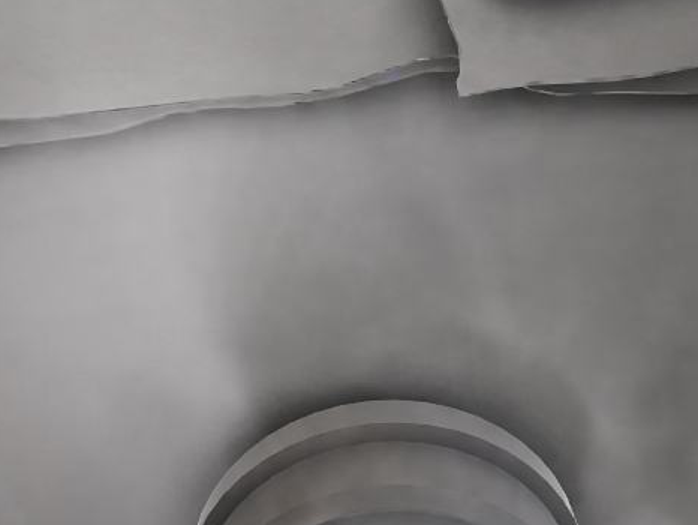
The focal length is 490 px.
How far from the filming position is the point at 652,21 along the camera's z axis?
78mm

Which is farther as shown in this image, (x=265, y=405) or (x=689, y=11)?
(x=265, y=405)

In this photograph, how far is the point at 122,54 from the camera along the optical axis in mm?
92

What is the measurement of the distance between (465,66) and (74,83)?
0.229 feet

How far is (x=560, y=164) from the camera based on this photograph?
9.8 cm

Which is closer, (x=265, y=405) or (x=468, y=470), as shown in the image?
(x=468, y=470)

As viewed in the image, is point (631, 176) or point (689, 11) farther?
point (631, 176)

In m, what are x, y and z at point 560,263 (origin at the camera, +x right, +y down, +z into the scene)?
(0.045, 0.000, 0.103)

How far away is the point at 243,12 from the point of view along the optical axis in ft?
0.294

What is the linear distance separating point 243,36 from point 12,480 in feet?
0.371

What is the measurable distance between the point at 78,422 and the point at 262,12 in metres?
0.096

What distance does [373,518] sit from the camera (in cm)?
9.2

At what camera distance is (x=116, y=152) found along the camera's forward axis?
0.101 meters

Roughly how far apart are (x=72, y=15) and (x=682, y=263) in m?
0.128

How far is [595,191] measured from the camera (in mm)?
99

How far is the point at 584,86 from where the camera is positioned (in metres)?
0.089

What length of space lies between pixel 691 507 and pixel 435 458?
2.97 inches

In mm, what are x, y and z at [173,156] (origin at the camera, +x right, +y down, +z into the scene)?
(-35, -21, 101)

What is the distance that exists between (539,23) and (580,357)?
0.228 feet

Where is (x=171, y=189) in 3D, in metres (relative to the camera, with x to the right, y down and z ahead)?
(-0.036, -0.015, 0.102)

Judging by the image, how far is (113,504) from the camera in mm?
120
